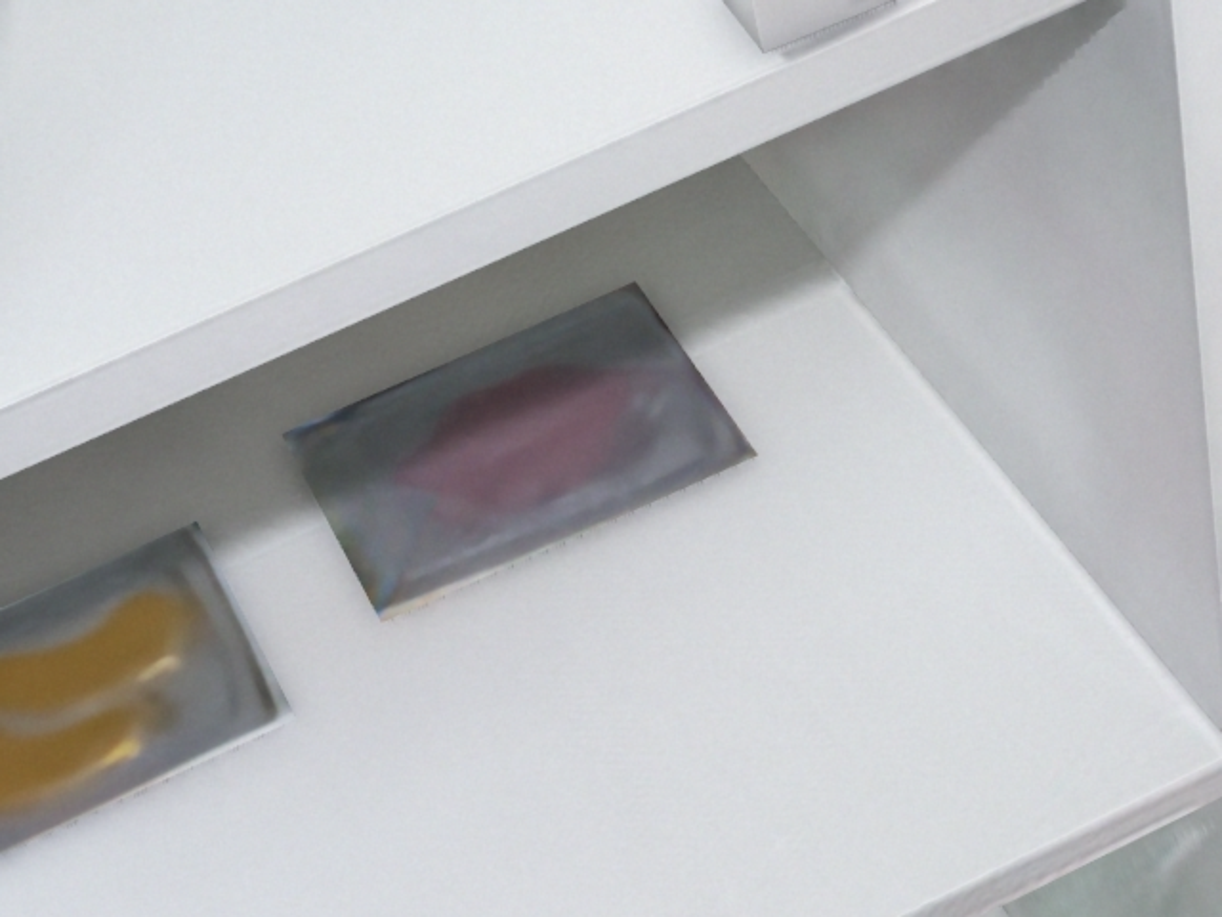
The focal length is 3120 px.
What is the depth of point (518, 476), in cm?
84.6
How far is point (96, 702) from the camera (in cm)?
81.6
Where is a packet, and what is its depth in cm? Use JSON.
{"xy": [558, 404], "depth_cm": 86.3}
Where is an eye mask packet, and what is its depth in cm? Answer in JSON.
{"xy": [140, 652], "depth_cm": 82.6}
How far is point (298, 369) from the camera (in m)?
0.901
